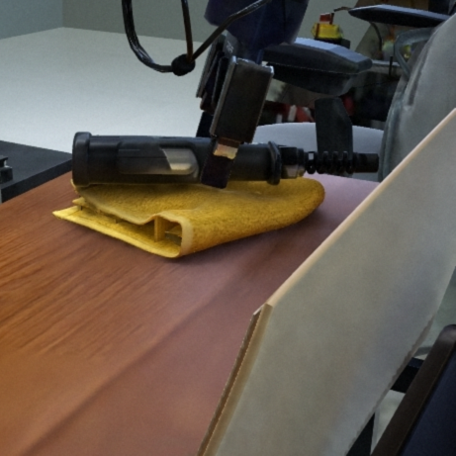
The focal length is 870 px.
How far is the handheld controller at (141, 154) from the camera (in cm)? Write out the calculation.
True size ≈ 4.1 cm
Edge pixels: (141, 135), (141, 184)
Size in the image = 184 - 135 = 49 px
Distance = focal length · true size / size in the image = 870 · 4.1 / 49 = 72.8 cm
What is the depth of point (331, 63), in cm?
126.3
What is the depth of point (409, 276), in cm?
52.5
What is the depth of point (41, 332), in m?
0.547
